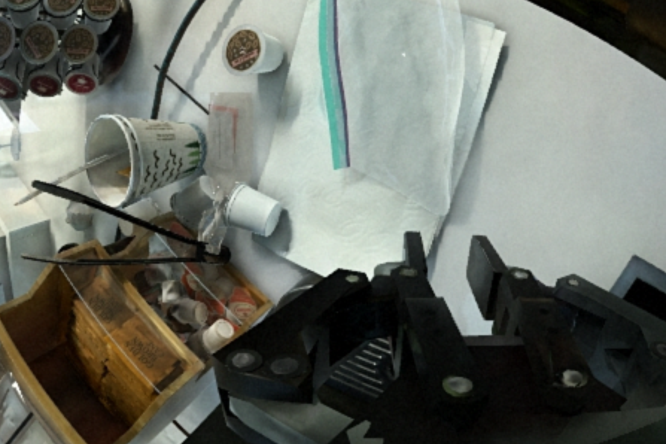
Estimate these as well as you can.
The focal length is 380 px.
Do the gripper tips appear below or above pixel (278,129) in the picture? The gripper tips appear below pixel (278,129) in the picture.
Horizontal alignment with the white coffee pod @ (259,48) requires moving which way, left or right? Should be left.
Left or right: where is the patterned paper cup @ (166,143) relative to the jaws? Left, no doubt.
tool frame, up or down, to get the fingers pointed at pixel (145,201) You'd move down.
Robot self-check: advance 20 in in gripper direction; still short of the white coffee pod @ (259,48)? no
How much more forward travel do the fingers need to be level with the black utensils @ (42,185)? The black utensils @ (42,185): 6.9 cm.
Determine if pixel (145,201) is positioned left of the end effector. yes
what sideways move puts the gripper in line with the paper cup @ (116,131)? About 30.1 cm to the left, I think.
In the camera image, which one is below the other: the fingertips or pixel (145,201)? The fingertips appear below pixel (145,201) in the camera image.
